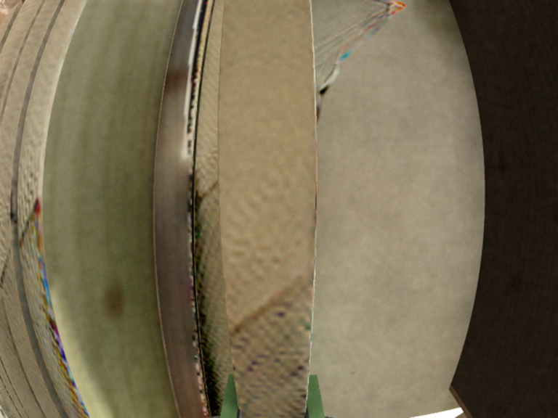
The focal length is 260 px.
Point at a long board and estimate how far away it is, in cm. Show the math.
Pixel: (277, 251)
Opposite edges: (218, 208), (316, 208)
Apparent size = 316 − 218 = 98 px
True size ≈ 2.9 cm
Depth = focal length × true size ÷ apparent size = 260 × 2.9 ÷ 98 = 7.7 cm
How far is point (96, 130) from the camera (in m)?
0.103
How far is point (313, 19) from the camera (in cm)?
32.1
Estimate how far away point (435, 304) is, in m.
0.306
